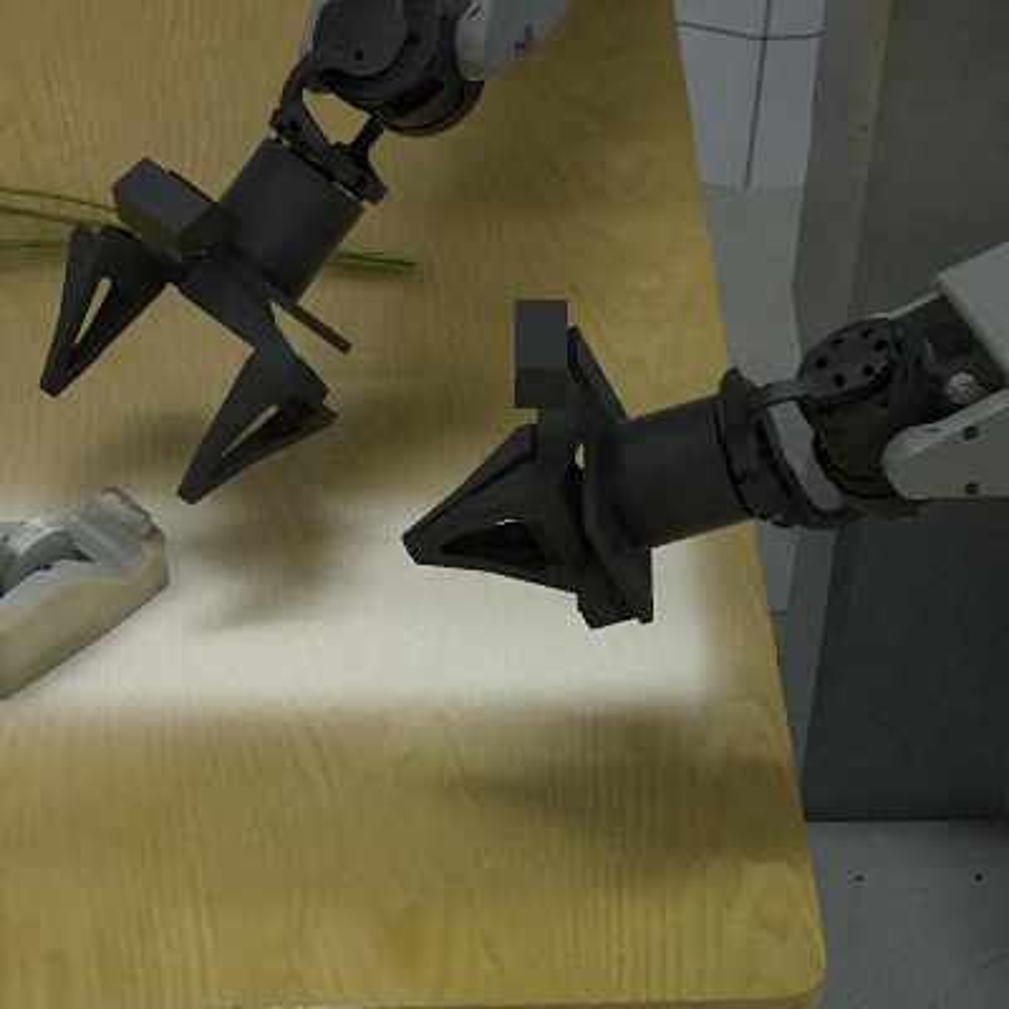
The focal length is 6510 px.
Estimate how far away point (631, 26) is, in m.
3.299
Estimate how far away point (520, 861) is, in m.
2.910
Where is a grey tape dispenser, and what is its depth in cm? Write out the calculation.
Position in the image: (8, 599)
Edges: (0, 522), (83, 647)
Span in pixels = sqrt((83 - 0)^2 + (647 - 522)^2) = 150 px
Actual span: about 6.9 cm
Distance from the camera = focal length * actual span / span in pixels = 6510 * 6.9 / 150 = 299.5 cm
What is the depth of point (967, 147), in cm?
317.2
